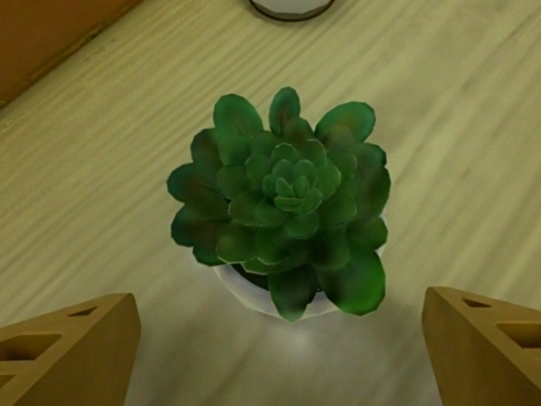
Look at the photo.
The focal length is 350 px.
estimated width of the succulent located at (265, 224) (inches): 2.1
